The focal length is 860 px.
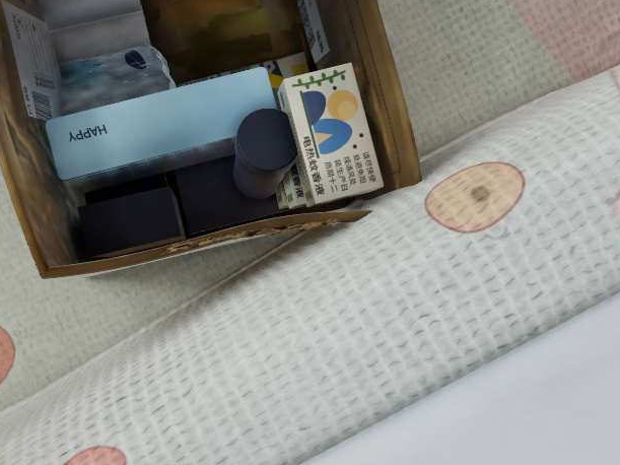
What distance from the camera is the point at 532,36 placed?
730 mm

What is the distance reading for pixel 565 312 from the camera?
0.480 metres

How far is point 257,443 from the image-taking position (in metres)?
0.457

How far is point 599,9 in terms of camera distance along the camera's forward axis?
0.684 metres

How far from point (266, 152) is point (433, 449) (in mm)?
251

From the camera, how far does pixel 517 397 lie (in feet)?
1.315

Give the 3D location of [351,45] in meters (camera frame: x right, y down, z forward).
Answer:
(0.028, -0.126, 0.582)

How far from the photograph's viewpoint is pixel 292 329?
47.2 centimetres

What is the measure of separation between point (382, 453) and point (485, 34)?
44.9 centimetres

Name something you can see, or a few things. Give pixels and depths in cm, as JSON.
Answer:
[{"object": "dark case", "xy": [137, 212], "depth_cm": 56.3}, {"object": "dark blue cylinder", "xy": [260, 134], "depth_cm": 57.3}, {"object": "small printed box", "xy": [328, 162], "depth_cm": 55.8}, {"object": "light blue box", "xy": [174, 115], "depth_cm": 57.5}]

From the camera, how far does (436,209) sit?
1.629ft

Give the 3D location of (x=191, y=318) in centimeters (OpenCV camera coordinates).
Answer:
(-7.4, 5.3, 53.6)

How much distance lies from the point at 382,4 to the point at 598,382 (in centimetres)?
46.5

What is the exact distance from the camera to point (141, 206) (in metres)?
0.564
